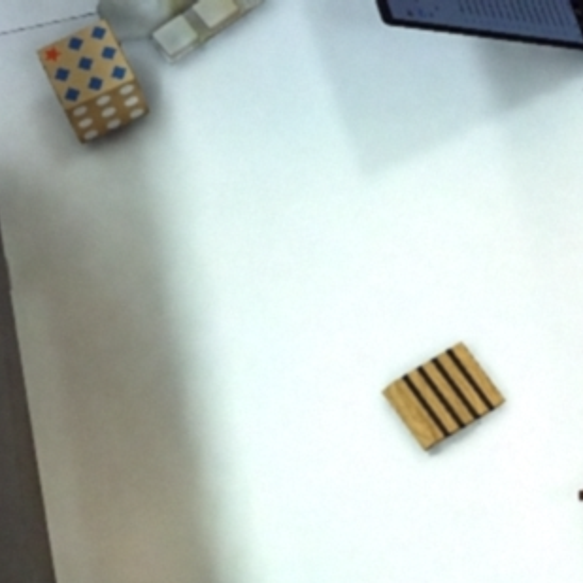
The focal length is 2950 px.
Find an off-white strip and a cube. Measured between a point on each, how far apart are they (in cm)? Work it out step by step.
Off-white strip: pixel (174, 42), depth ≈ 220.6 cm
Cube: pixel (93, 100), depth ≈ 215.0 cm
Gap across the image ≈ 7.2 cm
Depth gap = 220.6 - 215.0 = 5.6 cm
Distance = √(gap across the image² + depth gap²) = √(7.2² + 5.6²) = 9.1 cm
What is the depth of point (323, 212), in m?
2.164
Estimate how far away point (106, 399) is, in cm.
212.1
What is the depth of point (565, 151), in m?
2.170
